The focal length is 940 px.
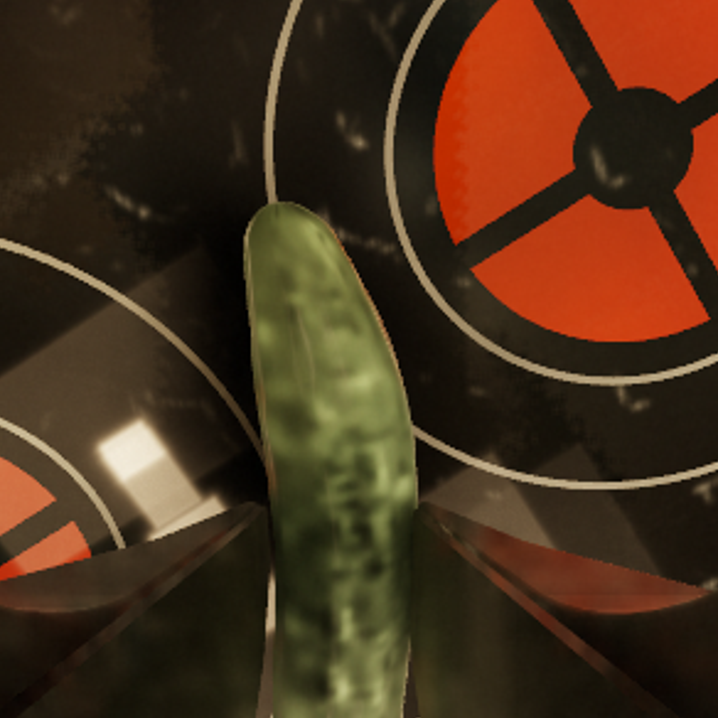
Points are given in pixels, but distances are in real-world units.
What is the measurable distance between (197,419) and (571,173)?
0.191 ft

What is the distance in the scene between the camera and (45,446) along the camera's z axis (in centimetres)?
12.5

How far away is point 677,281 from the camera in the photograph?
4.82 inches

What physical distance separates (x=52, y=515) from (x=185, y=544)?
6.1 centimetres

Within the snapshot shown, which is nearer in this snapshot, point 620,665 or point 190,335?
point 620,665

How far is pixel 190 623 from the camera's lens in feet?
0.213

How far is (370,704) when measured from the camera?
11.1cm

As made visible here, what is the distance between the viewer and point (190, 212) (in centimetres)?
11.7

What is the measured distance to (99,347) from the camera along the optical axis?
12.2cm

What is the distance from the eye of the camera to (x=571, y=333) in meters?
0.124

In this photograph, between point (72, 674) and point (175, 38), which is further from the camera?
point (175, 38)

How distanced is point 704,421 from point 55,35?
98 mm

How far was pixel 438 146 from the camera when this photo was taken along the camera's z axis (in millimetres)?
116

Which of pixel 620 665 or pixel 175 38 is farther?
pixel 175 38

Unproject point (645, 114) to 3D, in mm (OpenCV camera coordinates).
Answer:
(36, -30, 116)

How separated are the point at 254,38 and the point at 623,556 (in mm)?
86

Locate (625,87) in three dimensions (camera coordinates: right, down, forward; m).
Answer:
(0.033, -0.034, 0.115)
